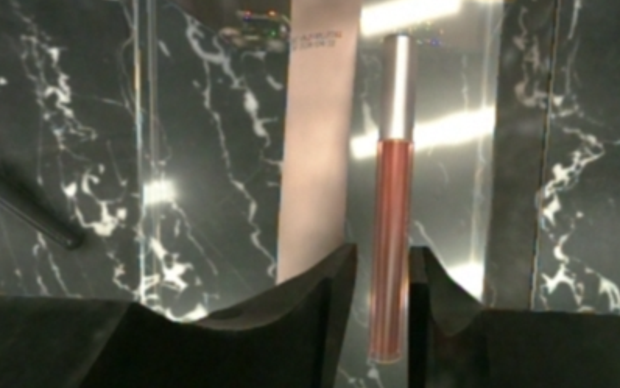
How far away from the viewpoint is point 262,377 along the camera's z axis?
0.237 ft

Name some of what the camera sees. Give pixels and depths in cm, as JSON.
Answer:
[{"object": "red lip gloss", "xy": [390, 265], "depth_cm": 14.7}, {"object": "pink cream tube", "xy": [307, 245], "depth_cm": 14.7}]

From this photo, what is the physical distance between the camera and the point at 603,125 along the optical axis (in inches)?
7.74

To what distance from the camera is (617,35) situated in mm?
192

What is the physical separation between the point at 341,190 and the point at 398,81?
47 mm

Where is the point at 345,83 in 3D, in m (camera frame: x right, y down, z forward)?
(0.017, -0.041, 0.144)

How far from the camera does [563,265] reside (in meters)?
0.208

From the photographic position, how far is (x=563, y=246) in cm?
20.7

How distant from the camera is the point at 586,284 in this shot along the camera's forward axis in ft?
0.669

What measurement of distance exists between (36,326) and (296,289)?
2.44 inches

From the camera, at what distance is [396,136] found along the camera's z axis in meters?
0.144

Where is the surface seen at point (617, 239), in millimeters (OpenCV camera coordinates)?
(202, 29, 197)

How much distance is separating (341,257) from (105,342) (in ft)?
0.301

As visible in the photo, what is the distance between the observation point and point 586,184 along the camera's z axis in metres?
0.201
